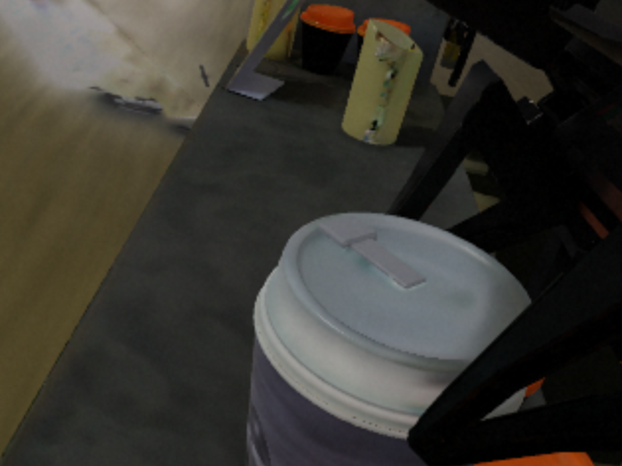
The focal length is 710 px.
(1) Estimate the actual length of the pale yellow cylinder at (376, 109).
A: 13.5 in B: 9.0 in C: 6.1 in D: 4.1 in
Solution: C
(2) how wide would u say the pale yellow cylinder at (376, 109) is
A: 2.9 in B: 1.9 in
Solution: A
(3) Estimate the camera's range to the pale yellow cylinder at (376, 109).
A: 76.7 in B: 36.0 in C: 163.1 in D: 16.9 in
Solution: B
